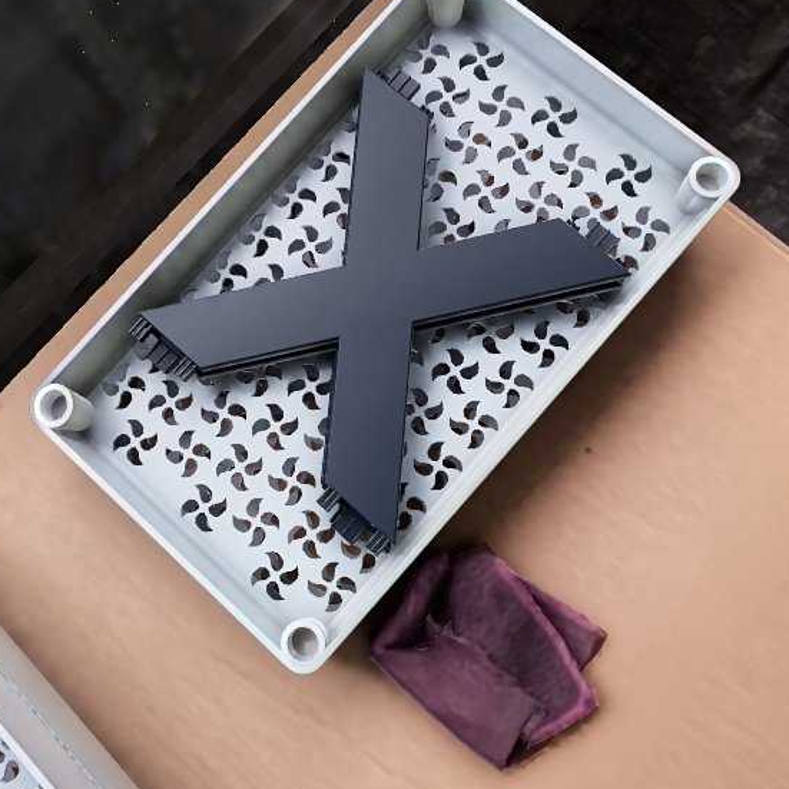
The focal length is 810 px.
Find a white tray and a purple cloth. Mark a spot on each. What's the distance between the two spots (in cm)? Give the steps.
White tray: at (583, 80), depth ≈ 37.3 cm
Purple cloth: at (481, 616), depth ≈ 36.9 cm
Difference in the image plane ≈ 25.0 cm
Depth difference = 37.3 - 36.9 = 0.4 cm
Straight-line distance = √(difference in the image plane² + depth difference²) = √(25.0² + 0.4²) = 25.0 cm
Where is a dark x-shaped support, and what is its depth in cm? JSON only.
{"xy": [504, 311], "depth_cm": 35.9}
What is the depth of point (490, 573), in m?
0.374
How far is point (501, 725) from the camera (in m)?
0.365
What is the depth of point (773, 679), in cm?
36.9
